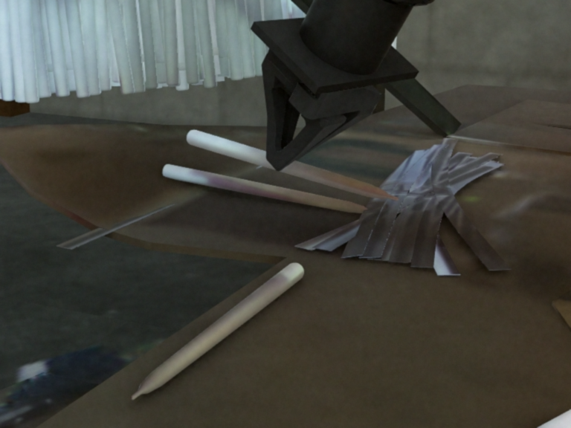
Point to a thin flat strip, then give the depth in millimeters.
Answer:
(469, 232), 737 millimeters

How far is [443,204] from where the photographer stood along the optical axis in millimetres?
807

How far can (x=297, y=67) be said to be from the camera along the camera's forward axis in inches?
24.38

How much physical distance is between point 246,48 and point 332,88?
0.367 meters

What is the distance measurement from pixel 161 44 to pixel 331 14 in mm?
334

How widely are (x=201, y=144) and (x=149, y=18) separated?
0.641 ft

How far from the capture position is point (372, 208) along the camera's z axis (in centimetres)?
80.3

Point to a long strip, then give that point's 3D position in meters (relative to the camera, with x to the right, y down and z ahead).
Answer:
(97,233), at (-0.138, 0.015, 0.753)

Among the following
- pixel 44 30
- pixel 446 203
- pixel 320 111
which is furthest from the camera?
pixel 44 30

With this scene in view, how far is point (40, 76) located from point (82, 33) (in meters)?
0.055

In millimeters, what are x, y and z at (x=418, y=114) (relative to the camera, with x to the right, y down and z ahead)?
(139, -104, 1069)

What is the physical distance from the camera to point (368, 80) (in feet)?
2.118

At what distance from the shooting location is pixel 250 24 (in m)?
0.983

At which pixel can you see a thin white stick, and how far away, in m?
(186, 177), 0.870 m

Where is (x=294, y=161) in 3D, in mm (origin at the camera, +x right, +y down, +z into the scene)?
(6, -36, 706)

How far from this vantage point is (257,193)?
84.2 cm

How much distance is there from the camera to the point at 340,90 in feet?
2.069

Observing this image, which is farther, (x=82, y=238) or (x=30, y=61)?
(x=30, y=61)

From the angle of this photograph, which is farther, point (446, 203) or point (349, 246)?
point (446, 203)

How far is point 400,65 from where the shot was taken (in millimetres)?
677
